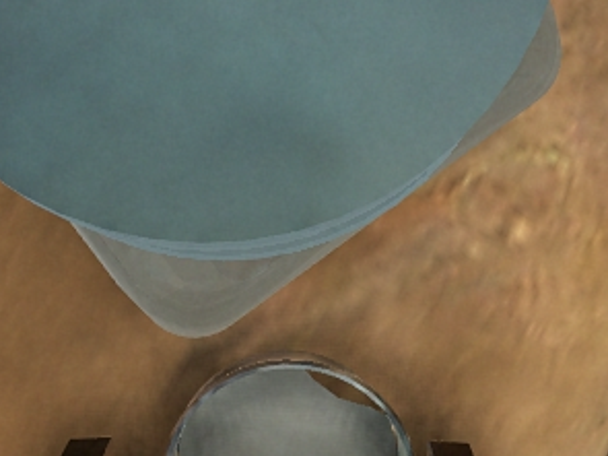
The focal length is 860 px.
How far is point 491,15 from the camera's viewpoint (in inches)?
1.81

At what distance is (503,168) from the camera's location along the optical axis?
15.8cm

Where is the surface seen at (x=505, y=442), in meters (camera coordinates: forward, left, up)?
(0.159, -0.037, -0.040)

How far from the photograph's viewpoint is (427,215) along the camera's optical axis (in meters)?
0.154

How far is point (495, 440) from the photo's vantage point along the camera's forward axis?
0.159 m

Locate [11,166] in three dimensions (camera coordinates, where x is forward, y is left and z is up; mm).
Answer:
(45, 15, 3)

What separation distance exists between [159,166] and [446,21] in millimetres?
17

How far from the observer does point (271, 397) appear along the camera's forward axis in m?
0.154

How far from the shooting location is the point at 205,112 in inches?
1.79

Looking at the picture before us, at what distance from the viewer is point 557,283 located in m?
0.157

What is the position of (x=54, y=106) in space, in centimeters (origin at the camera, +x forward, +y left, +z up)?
(4.5, 1.3, 0.6)

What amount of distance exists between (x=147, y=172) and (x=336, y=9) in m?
0.013

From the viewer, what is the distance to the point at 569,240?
0.158 meters

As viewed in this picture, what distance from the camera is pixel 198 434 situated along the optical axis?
0.154 metres
